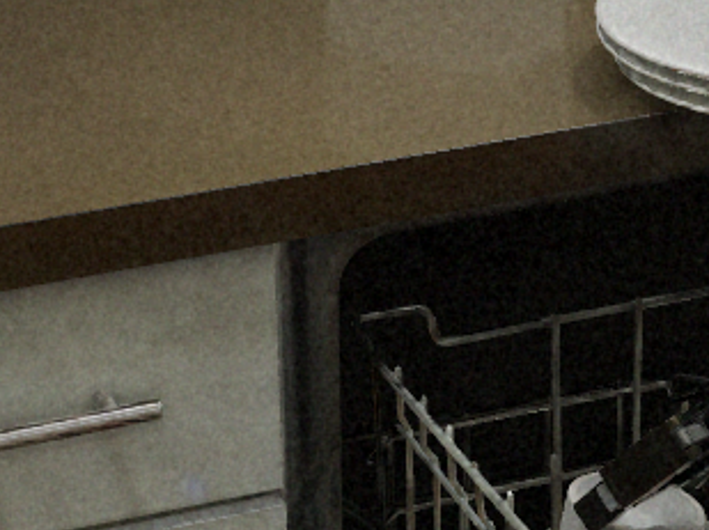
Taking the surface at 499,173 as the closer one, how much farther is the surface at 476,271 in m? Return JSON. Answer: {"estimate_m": 0.74}
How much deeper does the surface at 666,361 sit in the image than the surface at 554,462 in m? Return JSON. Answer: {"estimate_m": 0.69}
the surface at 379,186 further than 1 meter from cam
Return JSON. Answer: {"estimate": true}
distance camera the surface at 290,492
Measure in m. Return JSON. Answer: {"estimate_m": 2.68}
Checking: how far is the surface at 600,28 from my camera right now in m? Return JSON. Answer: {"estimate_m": 2.66}
